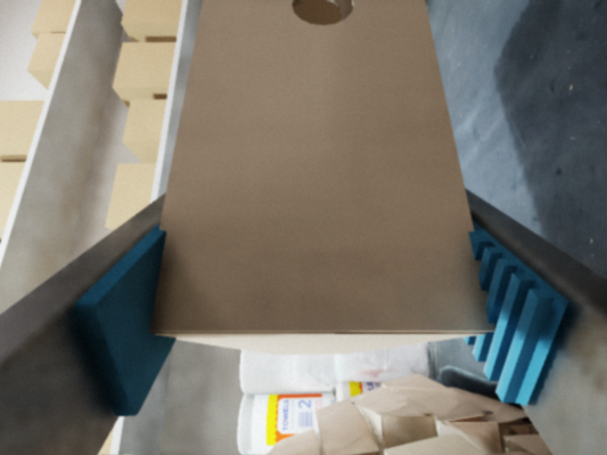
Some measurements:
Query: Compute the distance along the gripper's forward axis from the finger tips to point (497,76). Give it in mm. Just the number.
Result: 365
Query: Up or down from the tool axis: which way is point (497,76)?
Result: up
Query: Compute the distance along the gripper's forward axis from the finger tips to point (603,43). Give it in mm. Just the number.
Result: 218
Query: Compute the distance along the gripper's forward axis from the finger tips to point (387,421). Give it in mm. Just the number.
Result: 140
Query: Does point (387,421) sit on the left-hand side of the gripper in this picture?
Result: No
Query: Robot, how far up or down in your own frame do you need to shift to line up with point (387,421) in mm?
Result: down by 288
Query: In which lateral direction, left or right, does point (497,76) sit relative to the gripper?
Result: right
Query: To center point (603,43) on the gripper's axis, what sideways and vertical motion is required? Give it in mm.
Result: right by 238, then up by 63
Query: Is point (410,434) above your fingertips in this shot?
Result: No
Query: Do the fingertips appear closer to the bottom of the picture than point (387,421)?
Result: No
